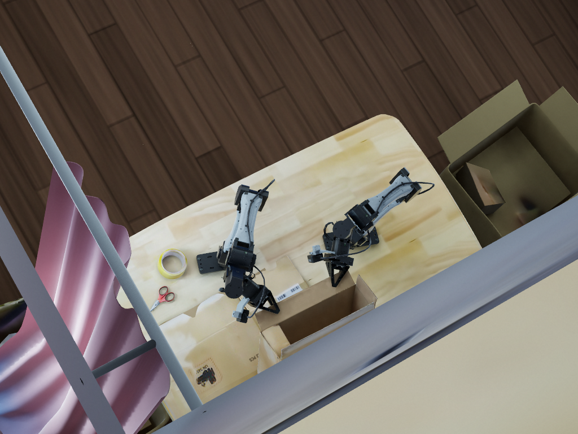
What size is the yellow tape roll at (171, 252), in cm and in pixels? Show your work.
True size ≈ 10.4 cm
Edges: (165, 277), (179, 250)
Size in pixels = √((179 - 165)² + (277 - 250)²) = 30 px
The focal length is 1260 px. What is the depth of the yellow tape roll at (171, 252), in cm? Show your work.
Depth = focal length · true size / size in pixels = 1260 · 10.4 / 30 = 436.8 cm
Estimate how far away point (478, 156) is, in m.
5.216
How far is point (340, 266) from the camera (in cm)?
406.5
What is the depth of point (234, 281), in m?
3.838
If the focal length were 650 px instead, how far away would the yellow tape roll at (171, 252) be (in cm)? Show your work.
Depth = focal length · true size / size in pixels = 650 · 10.4 / 30 = 225.3 cm
